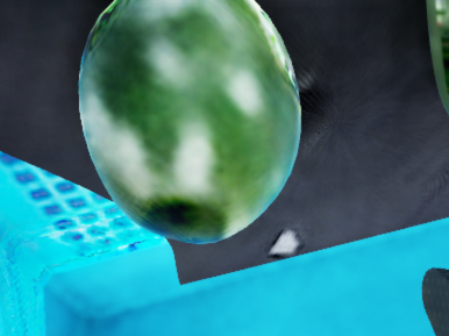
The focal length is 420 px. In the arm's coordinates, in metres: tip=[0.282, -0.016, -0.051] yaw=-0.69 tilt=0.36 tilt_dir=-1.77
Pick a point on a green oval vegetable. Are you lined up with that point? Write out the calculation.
Green oval vegetable: at (158, 66)
Spot straight below the gripper: (164, 142)
Gap right in the image ≈ 0.001 m
Gap up in the image ≈ 0.013 m
Image right, in the arm's axes = (cos(yaw), sin(yaw)) = (cos(-0.69), sin(-0.69)) = (0.771, -0.637)
Image up, in the arm's axes = (-sin(yaw), cos(yaw)) = (0.637, 0.771)
Move = gap right · image right + gap up · image up = 0.001 · (0.771, -0.637) + 0.013 · (0.637, 0.771) = (0.009, 0.009) m
New position = tip + move = (0.282, -0.016) + (0.009, 0.009) = (0.291, -0.007) m
Distance to move = √(0.009² + 0.009²) = 0.013 m
Lined up (within 0.02 m)? 0.013 < 0.02, so yes
